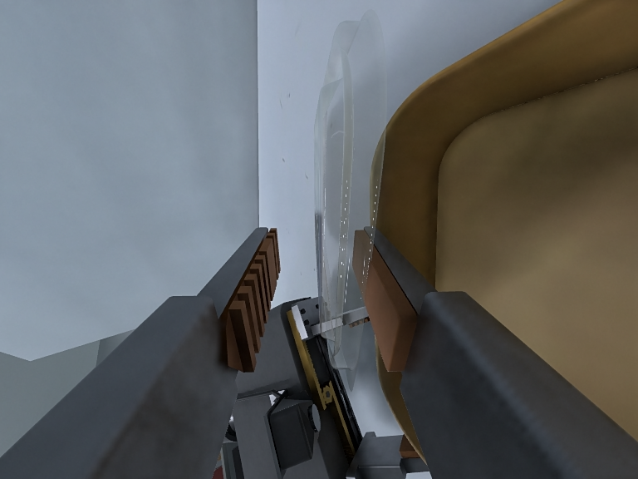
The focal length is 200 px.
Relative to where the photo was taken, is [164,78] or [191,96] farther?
[191,96]

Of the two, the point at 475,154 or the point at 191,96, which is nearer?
the point at 475,154

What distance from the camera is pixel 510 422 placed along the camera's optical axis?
1.7 cm

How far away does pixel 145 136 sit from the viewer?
0.312 meters

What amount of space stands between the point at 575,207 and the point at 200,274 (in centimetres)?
68.1

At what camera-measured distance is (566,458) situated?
0.014 metres

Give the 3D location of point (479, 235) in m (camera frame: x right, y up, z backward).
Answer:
(0.072, 0.002, -0.090)

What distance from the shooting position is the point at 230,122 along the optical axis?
1.143 ft

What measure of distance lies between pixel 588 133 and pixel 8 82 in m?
0.480

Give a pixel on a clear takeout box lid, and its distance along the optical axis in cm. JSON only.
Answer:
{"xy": [345, 256], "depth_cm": 5.0}

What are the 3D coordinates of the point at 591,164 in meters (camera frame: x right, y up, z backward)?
(0.082, 0.023, -0.061)

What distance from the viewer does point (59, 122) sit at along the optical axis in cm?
26.4

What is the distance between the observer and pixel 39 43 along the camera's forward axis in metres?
0.218

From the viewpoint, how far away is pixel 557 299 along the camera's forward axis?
0.073 meters

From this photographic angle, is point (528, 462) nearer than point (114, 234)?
Yes

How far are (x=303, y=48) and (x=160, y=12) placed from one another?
19.7 cm

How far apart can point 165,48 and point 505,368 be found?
0.411m

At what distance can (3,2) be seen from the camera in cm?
19.4
